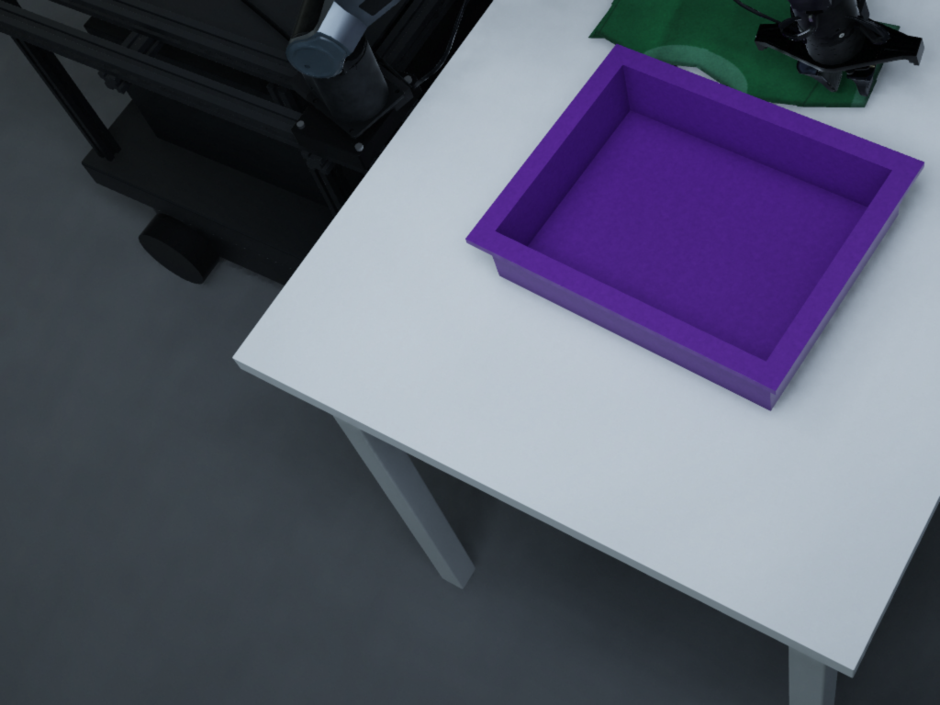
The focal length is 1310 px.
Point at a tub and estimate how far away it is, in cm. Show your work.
Location: (727, 195)
Edges: (545, 135), (850, 288)
Apparent size = √((850 - 545)² + (288 - 135)²) = 341 px
True size ≈ 35.0 cm
Depth = focal length × true size / apparent size = 1310 × 35.0 / 341 = 134.5 cm
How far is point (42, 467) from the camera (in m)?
2.294
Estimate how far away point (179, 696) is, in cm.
203.4
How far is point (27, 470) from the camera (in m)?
2.298
